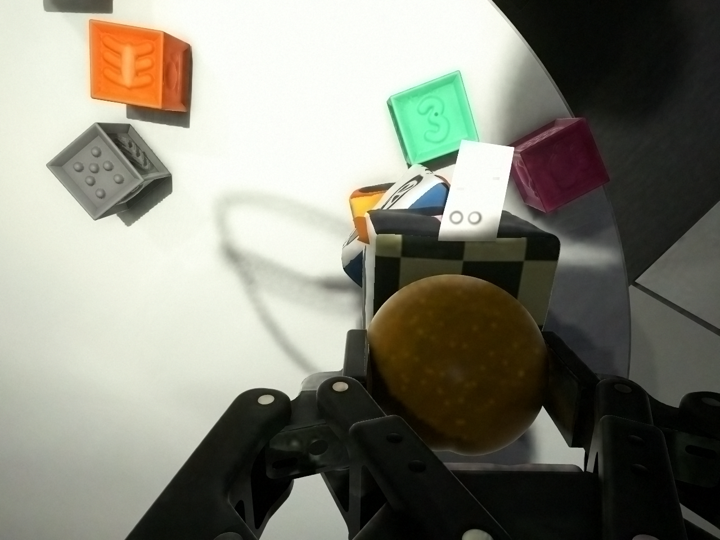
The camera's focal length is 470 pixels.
From the viewpoint of this photo, pixel (415, 342) is 0.136 meters away.
The grey cube at (97, 161) is at a depth of 0.367 meters.
The orange cube at (124, 65) is at a depth of 0.343 meters.
The distance from the camera to the round fruit at (448, 331) is 0.134 meters.
The mint green cube at (435, 107) lies at roughly 0.350 meters from the camera.
Along the camera's viewing axis, pixel (680, 53) is 1.060 meters out.
